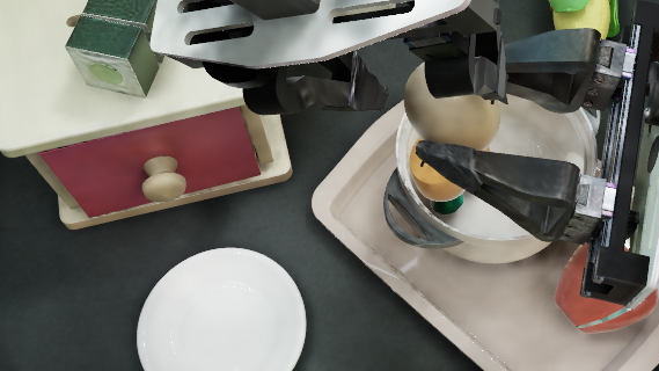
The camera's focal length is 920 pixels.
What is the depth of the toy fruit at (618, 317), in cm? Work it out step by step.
Actual span ~ 4.4 cm
Opposite edges: (586, 333), (657, 299)
Apparent span = sqrt((657 - 586)**2 + (333 - 299)**2) = 79 px
Distance = focal length * actual span / apparent span = 920 * 4.4 / 79 = 51.2 cm
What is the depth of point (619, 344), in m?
0.54
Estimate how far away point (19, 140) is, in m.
0.49
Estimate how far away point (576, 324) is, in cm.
52.1
